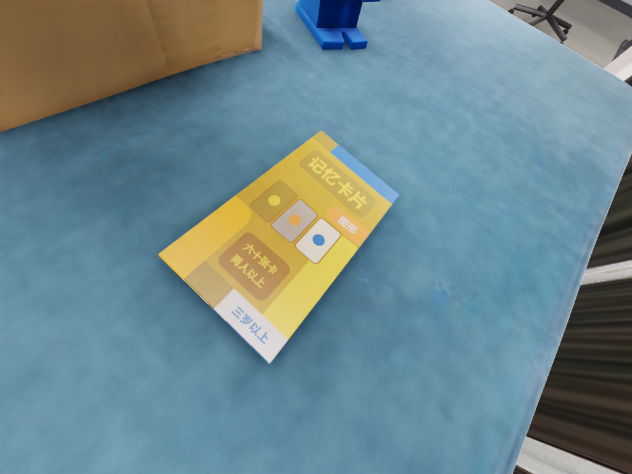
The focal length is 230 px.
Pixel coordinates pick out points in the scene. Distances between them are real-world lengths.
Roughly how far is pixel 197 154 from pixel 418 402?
245mm

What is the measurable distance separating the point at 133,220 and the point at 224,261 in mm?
84

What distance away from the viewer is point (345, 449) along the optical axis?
0.427 ft

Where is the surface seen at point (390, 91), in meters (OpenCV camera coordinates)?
(0.089, -0.174, 0.274)

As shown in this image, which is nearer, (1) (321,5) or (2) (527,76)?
(1) (321,5)

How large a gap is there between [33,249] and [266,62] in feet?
0.870

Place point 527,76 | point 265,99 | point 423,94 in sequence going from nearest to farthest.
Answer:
point 265,99, point 423,94, point 527,76

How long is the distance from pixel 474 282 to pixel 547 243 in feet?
0.325

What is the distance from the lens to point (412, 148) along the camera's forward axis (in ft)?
0.787

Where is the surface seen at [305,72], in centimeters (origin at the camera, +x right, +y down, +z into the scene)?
(-1.2, -18.8, 26.2)

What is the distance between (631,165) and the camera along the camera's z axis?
0.543 m

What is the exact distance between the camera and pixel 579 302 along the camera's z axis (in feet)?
1.918

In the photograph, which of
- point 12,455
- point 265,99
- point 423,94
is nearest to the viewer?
point 12,455

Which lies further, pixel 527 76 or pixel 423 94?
pixel 527 76

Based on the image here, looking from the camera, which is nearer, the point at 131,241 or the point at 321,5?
the point at 131,241

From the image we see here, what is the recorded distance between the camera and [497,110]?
0.967 ft

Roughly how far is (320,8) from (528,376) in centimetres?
41.1

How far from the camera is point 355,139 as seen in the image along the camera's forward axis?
0.761 ft

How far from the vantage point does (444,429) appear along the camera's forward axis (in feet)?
0.466

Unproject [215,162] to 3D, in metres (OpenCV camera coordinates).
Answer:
(-0.085, -0.063, 0.194)

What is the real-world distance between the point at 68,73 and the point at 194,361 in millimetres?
232

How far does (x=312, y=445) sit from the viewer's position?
5.06 inches

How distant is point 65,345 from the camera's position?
12.9 centimetres
